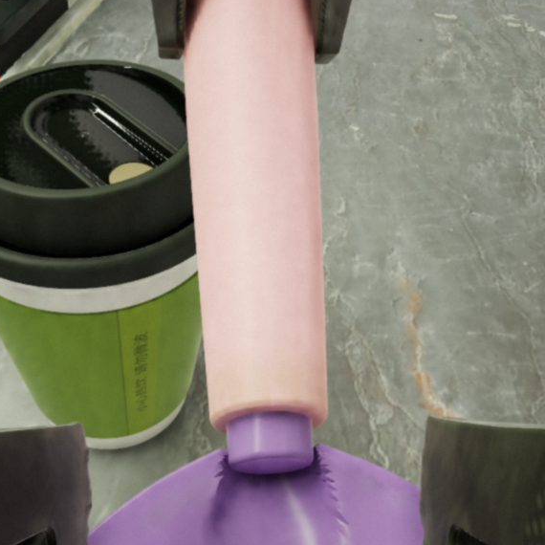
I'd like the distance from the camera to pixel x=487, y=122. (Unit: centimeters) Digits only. 44.5
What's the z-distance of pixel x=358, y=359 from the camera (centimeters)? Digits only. 31.8
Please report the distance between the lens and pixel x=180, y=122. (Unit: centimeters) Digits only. 21.5
